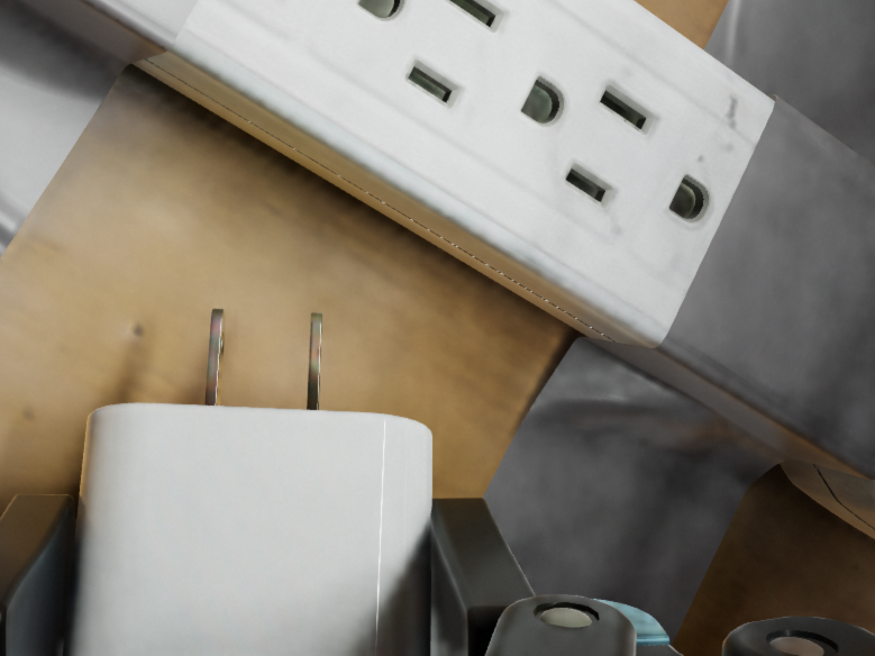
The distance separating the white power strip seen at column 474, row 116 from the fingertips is 7 cm.
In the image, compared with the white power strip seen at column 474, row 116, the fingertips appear lower.
